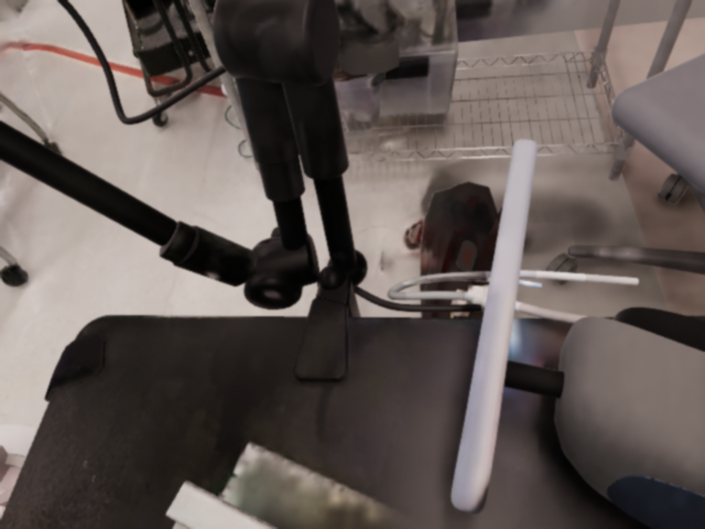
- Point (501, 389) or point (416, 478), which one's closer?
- Point (501, 389)
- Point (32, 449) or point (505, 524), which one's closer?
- Point (505, 524)
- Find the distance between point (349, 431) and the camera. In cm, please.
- Roughly 27.1cm
